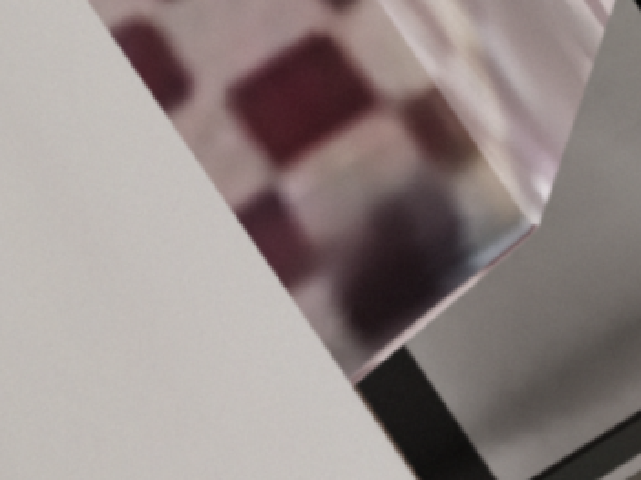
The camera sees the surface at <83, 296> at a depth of 1.81 m.
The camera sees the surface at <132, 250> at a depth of 1.92 m.
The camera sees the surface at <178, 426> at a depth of 1.83 m.
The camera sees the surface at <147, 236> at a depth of 1.96 m.
